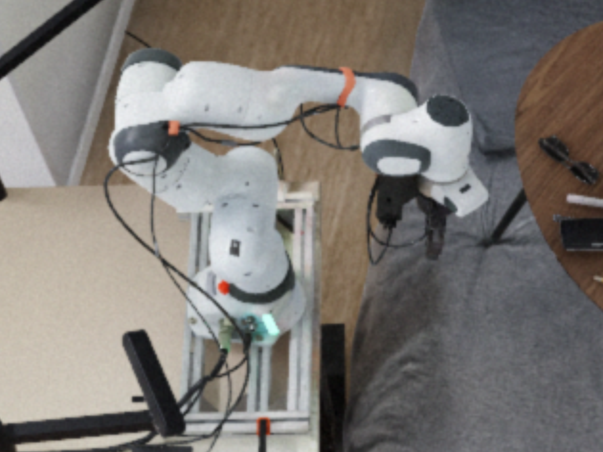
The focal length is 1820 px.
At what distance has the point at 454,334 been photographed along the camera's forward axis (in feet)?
12.289

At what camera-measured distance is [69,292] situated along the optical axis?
3.567 m

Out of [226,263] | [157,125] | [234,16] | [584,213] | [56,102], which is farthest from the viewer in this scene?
[234,16]

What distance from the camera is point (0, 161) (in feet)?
14.757

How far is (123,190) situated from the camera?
367.3 cm

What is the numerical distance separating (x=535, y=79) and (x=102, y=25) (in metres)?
1.551

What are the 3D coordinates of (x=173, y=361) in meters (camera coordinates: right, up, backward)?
(-0.244, -0.257, -3.467)

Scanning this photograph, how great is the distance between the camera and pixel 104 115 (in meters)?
4.711

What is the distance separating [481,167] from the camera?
395.8cm

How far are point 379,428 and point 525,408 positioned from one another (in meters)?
0.302

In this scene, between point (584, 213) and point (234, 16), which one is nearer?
point (584, 213)

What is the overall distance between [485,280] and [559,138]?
48.2 cm

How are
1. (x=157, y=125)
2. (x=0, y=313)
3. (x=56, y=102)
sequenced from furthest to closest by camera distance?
(x=56, y=102) > (x=0, y=313) > (x=157, y=125)

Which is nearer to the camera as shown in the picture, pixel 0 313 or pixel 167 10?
pixel 0 313

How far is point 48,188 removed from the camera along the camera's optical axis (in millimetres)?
3694

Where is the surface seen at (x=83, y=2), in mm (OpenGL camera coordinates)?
(-416, 425, -3486)

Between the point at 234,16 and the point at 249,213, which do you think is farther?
the point at 234,16

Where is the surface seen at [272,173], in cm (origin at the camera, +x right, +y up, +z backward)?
(-5.0, 9.2, -317.9)

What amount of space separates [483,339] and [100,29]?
1496 mm

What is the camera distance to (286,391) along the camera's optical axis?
11.186ft

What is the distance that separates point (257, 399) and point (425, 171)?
0.647 m

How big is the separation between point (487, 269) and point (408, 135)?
95.8cm

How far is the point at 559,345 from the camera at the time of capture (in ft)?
12.135
